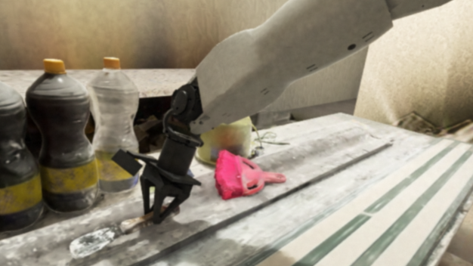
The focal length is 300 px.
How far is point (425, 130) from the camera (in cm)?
172.2
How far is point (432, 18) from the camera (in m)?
1.572
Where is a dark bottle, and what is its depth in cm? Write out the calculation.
Pixel: (69, 118)
Opposite edges: (52, 73), (77, 211)
Size in the image = sqrt((77 - 52)^2 + (211 - 73)^2) = 140 px
True size: about 26.4 cm
Depth = focal length * true size / size in the image = 300 * 26.4 / 140 = 56.6 cm
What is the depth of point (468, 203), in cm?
81.5
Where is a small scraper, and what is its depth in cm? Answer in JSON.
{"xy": [91, 239], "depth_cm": 48.1}
